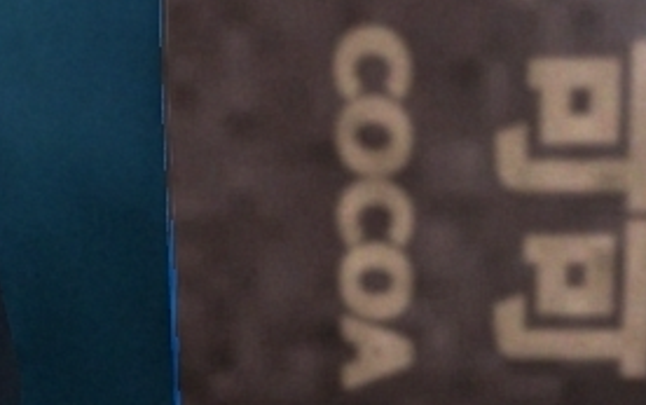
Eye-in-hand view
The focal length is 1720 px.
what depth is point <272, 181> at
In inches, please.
5.3 in.
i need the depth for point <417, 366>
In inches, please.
5.5 in.
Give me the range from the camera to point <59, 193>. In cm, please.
19.0 cm.
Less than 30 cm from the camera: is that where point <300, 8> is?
Yes.
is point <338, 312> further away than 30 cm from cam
No.
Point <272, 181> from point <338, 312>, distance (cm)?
1.2 cm.
